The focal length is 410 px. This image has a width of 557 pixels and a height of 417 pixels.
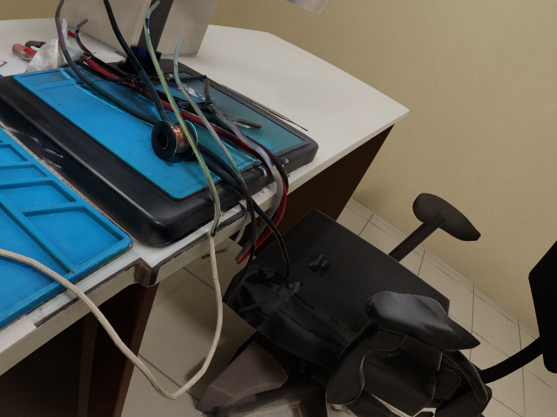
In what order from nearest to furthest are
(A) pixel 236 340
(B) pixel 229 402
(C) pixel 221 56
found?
(C) pixel 221 56 → (B) pixel 229 402 → (A) pixel 236 340

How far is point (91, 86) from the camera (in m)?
0.356

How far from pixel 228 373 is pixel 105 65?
83.2cm

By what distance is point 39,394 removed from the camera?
0.384 meters

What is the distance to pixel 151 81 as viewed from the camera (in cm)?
44.8

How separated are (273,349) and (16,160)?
40.62 inches

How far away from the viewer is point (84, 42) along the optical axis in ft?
1.831

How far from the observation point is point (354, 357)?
742 millimetres

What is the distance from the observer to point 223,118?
0.370 metres

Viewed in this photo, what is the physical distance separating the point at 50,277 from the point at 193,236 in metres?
0.113

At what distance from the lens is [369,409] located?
1.135m

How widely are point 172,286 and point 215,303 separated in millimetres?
160

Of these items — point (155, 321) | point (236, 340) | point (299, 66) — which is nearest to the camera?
point (299, 66)

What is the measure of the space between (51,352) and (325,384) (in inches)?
36.04

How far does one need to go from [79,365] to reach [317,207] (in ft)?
4.029

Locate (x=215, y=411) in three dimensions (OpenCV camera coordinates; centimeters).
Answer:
(-16.7, 53.8, 97.4)

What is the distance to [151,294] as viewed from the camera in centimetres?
27.4

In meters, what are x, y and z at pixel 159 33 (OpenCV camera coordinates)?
(-0.138, -0.210, 0.437)

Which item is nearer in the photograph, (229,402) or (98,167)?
(98,167)

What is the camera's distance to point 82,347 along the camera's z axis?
0.934 ft

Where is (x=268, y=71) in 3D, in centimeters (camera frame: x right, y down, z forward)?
(-1.9, -28.8, 82.3)

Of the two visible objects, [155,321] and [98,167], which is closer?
[98,167]

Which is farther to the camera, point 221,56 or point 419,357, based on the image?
point 419,357
